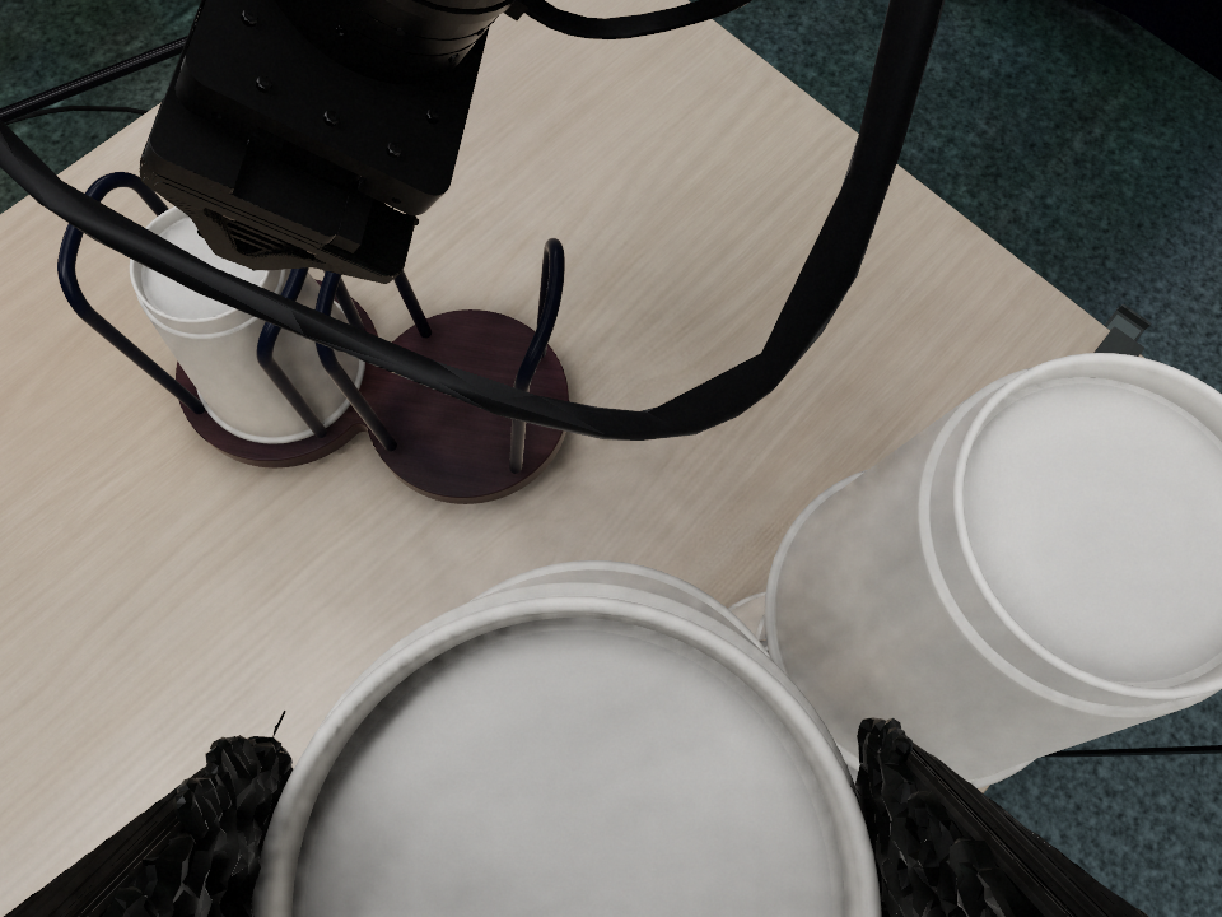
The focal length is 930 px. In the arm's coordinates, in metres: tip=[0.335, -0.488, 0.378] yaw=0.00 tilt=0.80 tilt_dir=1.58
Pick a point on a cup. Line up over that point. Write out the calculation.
Cup: at (1148, 539)
Spot straight below the gripper: (588, 775)
Error right in the image ~ 0.097 m
Error up in the image ~ 0.037 m
Image right, in the arm's axes = (cos(yaw), sin(yaw)) = (cos(0.00), sin(0.00)) = (1.000, 0.000)
Image up, in the arm's axes = (-sin(yaw), cos(yaw)) = (0.000, 1.000)
Move = error right * image right + error up * image up = 0.097 * (1.000, 0.000) + 0.037 * (0.000, 1.000) = (0.097, 0.037) m
Target = tip + move = (0.335, -0.488) + (0.097, 0.037) = (0.432, -0.451) m
Distance to move = sqrt(0.097**2 + 0.037**2) = 0.104 m
Lined up before the move (within 0.02 m)? 0.104 >= 0.02, so no
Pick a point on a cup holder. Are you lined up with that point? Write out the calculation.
Cup holder: at (447, 454)
Spot straight below the gripper: (588, 775)
Error right in the image ~ -0.072 m
Error up in the image ~ 0.159 m
Image right, in the arm's axes = (cos(yaw), sin(yaw)) = (cos(0.00), sin(0.00)) = (1.000, 0.000)
Image up, in the arm's axes = (-sin(yaw), cos(yaw)) = (0.000, 1.000)
Move = error right * image right + error up * image up = -0.072 * (1.000, 0.000) + 0.159 * (0.000, 1.000) = (-0.072, 0.159) m
Target = tip + move = (0.335, -0.488) + (-0.072, 0.159) = (0.263, -0.329) m
Distance to move = sqrt((-0.072)**2 + 0.159**2) = 0.175 m
Lined up (within 0.02 m)? 0.175 >= 0.02, so no
